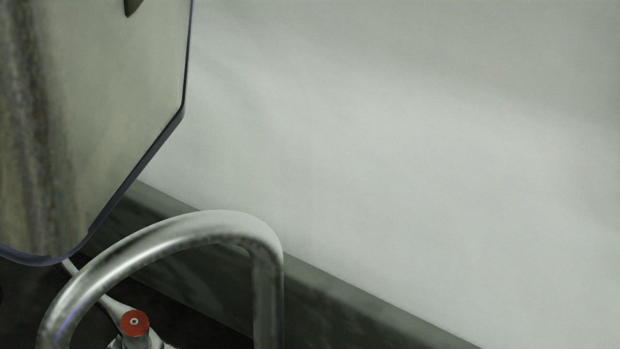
I need to know: is the faucet handle at pixel (x=121, y=315) nearer the camera than the faucet spout at pixel (x=137, y=243) is?
No.

Pick the farther one: the point at (x=146, y=314) or the point at (x=138, y=237).
point at (x=146, y=314)

What's the camera's distance to the point at (x=50, y=126)? Answer in centimeters. Leave out the unit.
111

Find the depth of the point at (x=3, y=203). Answer in centimeters. Leave out the unit.
117

Is the point at (x=166, y=343) located more distant from the camera compared to the point at (x=117, y=49)?
Yes.

In this image, is the point at (x=140, y=345) over 70 cm away from the camera?
Yes.

If you measured straight from the faucet handle at pixel (x=121, y=315) to the point at (x=166, y=343) with a ruler, what would you get? Answer in centimeters. Leave out the unit.
5

